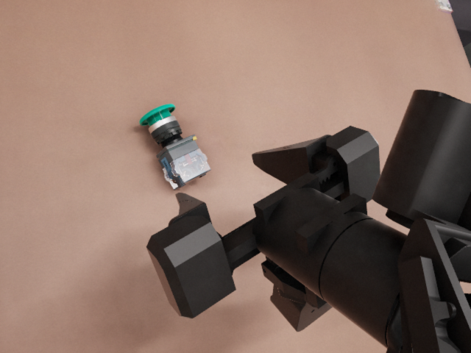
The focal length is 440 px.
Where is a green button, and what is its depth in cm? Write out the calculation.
Pixel: (187, 163)
Opposite edges: (156, 108), (192, 180)
Span in the image = sqrt((192 - 156)**2 + (180 - 108)**2) = 80 px
Actual span ~ 7.7 cm
Depth = focal length * actual span / span in the image = 440 * 7.7 / 80 = 42.4 cm
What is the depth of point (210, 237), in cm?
26.8
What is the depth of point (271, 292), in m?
0.449
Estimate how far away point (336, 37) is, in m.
0.634
